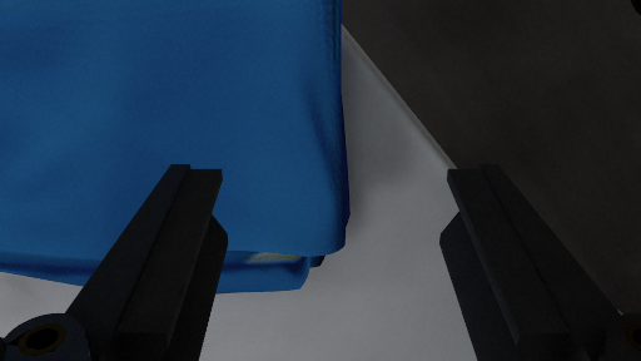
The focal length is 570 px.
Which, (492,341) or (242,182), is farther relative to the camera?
(242,182)

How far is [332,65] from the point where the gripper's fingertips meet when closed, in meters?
0.094

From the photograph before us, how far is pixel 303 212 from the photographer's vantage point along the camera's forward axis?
249 millimetres

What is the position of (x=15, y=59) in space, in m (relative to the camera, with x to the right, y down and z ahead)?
(-0.122, -0.048, 0.230)

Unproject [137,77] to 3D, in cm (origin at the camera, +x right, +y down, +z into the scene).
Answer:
(-7.3, -4.1, 22.8)

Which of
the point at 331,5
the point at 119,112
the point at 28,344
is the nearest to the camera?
the point at 28,344

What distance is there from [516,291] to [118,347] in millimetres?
64

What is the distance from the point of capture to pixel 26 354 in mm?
74

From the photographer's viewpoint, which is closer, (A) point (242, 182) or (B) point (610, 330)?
(B) point (610, 330)

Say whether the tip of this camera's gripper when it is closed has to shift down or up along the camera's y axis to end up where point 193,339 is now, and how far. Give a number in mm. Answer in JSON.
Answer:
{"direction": "down", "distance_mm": 25}

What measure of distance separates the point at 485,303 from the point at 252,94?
14.2cm

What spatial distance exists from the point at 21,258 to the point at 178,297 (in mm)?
239

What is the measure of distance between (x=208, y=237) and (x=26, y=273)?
211 mm

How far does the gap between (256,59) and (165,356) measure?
0.479 feet

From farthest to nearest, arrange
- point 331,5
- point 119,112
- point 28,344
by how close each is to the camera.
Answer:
point 119,112, point 331,5, point 28,344

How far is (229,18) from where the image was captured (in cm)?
21.8

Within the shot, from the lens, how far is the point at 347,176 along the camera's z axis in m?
0.293

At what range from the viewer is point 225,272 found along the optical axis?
28.1cm

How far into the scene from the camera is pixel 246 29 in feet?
0.718

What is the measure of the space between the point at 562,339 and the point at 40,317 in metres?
0.076

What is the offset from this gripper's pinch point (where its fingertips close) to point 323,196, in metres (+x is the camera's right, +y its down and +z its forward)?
(-0.002, 0.002, 0.102)

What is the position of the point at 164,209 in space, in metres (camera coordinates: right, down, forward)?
(-0.032, 0.006, 0.117)

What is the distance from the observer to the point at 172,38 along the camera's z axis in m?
0.222

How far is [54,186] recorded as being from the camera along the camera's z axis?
254 millimetres

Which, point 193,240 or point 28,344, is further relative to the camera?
point 193,240

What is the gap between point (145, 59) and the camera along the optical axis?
0.739 ft

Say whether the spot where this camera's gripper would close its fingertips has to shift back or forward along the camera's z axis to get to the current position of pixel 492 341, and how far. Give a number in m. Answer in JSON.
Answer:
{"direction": "back", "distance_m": 0.037}
